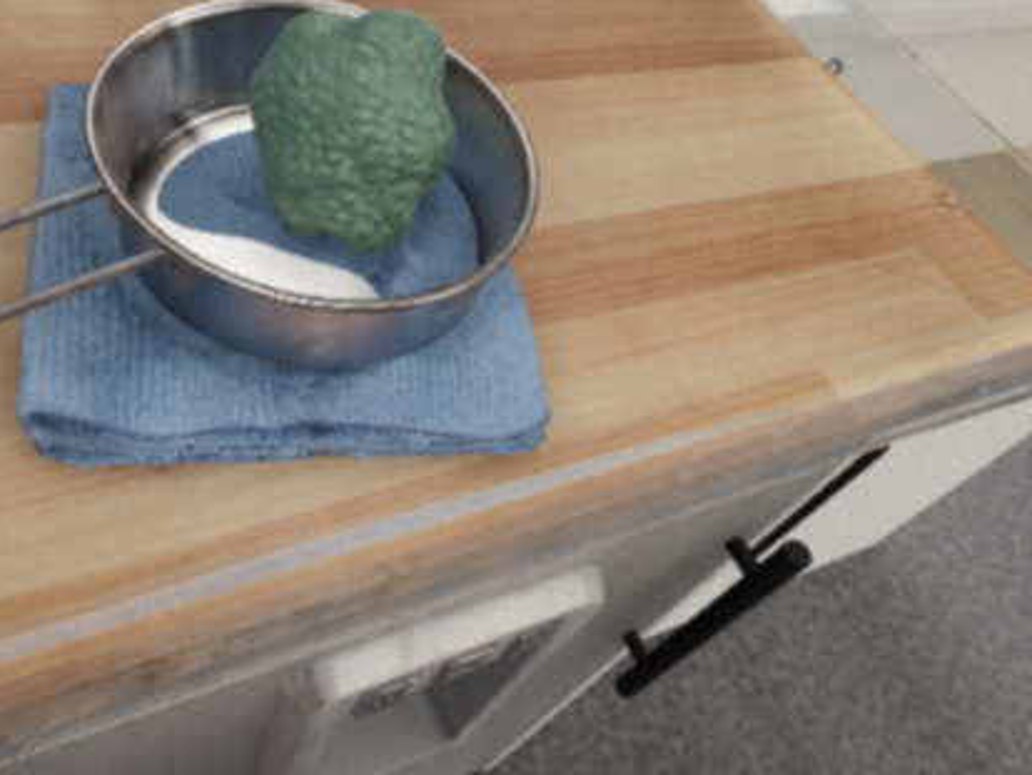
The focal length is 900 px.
Could a parallel gripper set to 32 millimeters close around the green broccoli at pixel x=345, y=158? Reply YES or NO.
Answer:
NO
What is the distance between the camera and the green broccoli at pixel x=345, y=158?
Answer:
~180 millimeters
